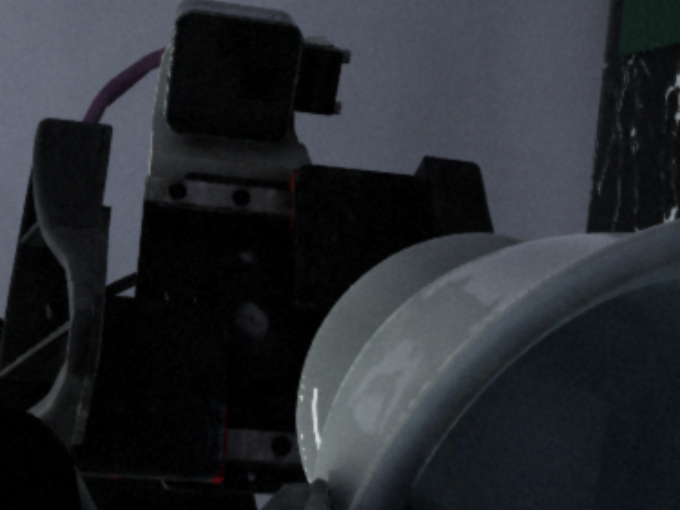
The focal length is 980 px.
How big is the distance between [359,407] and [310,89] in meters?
0.24

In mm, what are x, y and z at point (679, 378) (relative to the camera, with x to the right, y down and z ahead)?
(52, 19, 154)

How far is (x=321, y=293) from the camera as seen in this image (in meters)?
0.29

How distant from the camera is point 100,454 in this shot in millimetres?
257

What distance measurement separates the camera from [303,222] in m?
0.30

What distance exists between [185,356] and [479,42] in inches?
21.63

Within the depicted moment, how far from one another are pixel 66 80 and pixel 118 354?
48.2 centimetres

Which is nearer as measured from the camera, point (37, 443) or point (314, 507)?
point (37, 443)

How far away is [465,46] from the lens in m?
0.76

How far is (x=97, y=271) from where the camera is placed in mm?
214

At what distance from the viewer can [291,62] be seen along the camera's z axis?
32.0 cm

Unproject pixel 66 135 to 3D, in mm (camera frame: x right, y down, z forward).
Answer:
(-79, -35, 281)

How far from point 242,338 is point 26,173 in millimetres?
464

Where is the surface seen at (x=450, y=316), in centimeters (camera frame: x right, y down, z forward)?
(1.2, 0.7, 10.7)

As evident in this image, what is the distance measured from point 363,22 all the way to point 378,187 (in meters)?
0.46

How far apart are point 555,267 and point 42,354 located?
16.8 cm

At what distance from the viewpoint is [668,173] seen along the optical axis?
2.081 ft

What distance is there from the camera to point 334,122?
0.75 meters

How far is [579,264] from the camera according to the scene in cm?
8.4
